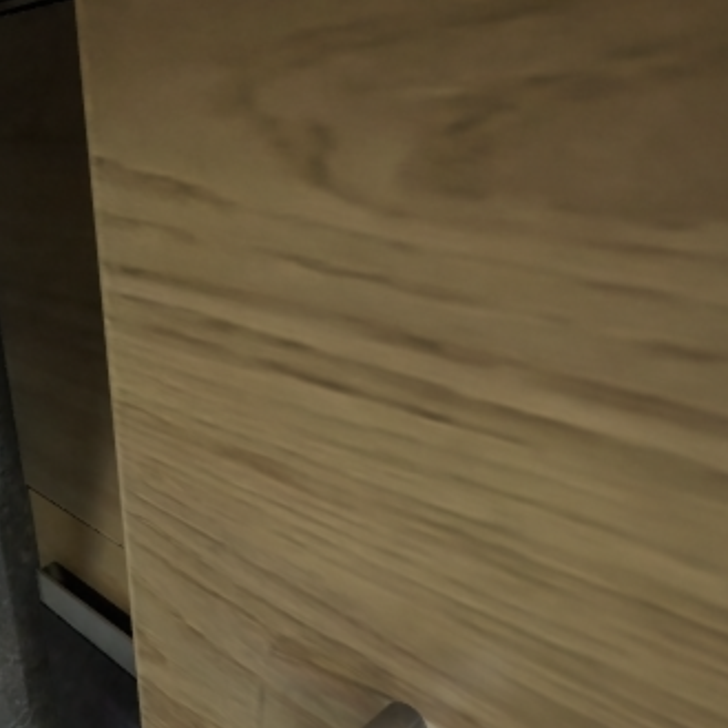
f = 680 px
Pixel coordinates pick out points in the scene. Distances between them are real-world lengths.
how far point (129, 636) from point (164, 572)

about 57.1 centimetres

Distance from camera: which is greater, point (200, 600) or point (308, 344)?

point (200, 600)

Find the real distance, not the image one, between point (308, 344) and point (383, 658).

about 4.9 centimetres

